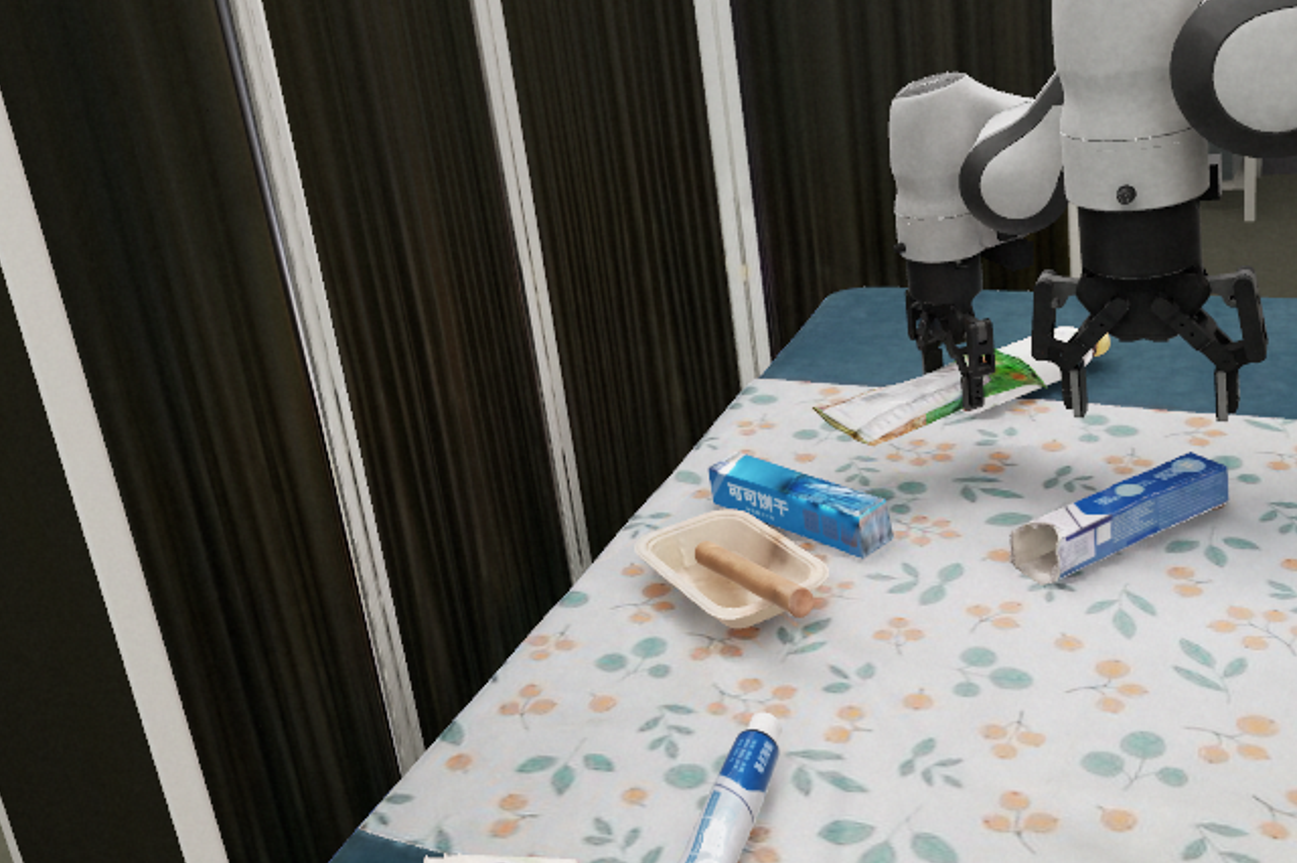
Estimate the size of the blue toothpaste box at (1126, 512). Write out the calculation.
Real size ~ 23.3 cm
Edges: (1013, 565), (1227, 466)
Size in pixels = sqrt((1227 - 1013)**2 + (565 - 466)**2) = 236 px
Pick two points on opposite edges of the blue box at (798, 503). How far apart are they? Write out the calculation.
Real size ~ 21.2 cm
Edges: (709, 474), (893, 535)
Size in pixels = sqrt((893 - 709)**2 + (535 - 474)**2) = 194 px
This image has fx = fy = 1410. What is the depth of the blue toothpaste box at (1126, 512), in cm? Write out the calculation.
Distance from the camera = focal length * real size / size in pixels = 1410 * 23.3 / 236 = 139.2 cm
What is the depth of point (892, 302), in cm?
202.8
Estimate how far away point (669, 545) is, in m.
1.42
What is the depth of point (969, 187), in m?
1.30
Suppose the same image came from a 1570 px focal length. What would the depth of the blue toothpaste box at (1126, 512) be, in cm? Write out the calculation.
Distance from the camera = focal length * real size / size in pixels = 1570 * 23.3 / 236 = 155.0 cm
